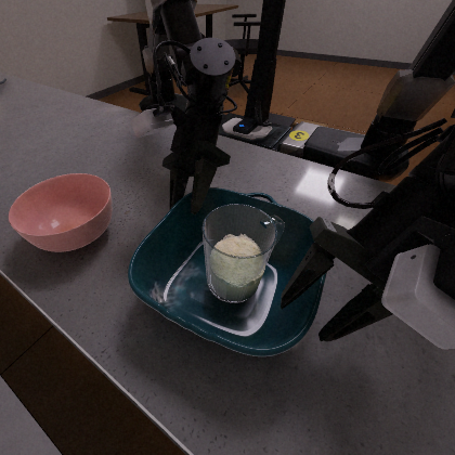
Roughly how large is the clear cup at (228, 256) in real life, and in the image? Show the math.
True size: about 12.2 cm
Edges: (211, 291), (253, 206)
Size in pixels = sqrt((253 - 211)^2 + (291 - 206)^2) = 95 px
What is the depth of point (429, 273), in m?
0.137
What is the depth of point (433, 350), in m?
0.291
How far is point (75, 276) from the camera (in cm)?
37.6
